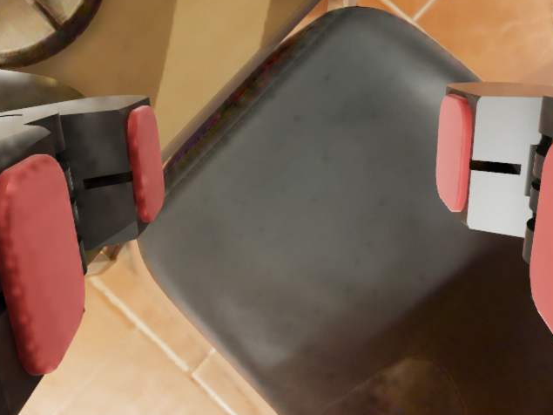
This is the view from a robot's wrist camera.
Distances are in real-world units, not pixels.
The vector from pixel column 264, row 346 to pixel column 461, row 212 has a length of 38.4 cm.
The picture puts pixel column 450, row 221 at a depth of 51.3 cm.
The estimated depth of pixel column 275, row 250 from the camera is 51.4 cm.
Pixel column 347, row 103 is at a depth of 51.5 cm.
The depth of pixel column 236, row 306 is 50.1 cm.
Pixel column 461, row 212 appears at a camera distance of 14.2 cm.
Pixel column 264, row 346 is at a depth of 49.2 cm.
